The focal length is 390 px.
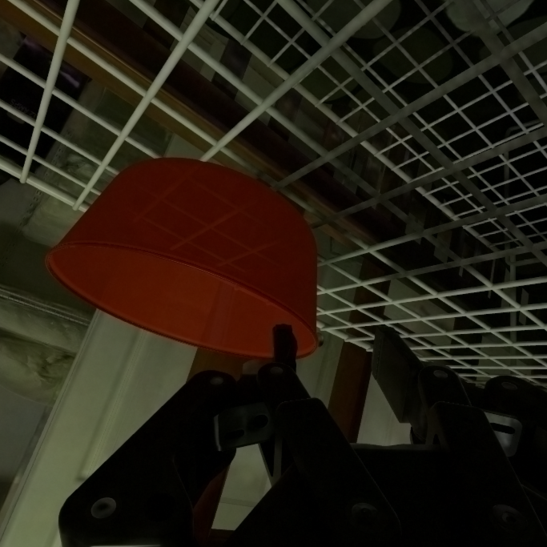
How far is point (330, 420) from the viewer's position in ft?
0.30

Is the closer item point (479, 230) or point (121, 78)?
point (121, 78)

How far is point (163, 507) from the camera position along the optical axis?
75 mm

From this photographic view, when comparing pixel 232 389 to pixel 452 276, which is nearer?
pixel 232 389

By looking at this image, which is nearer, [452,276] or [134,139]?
[134,139]

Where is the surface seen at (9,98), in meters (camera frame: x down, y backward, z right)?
(-0.670, -1.486, -1.015)

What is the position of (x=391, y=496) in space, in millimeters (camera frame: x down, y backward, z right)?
(45, -79, 24)

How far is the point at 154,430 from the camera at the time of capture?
0.301 ft

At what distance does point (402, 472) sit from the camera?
0.09 meters

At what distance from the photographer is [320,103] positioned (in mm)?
345

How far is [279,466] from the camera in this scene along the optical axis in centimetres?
9.9

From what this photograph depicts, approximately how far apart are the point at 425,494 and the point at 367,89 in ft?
0.32

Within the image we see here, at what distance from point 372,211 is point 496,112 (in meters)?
0.22

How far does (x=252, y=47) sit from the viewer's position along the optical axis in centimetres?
31.2

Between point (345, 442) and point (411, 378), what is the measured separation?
0.06m

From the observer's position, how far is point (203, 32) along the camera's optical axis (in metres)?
1.49

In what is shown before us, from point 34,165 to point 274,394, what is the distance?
1802 mm
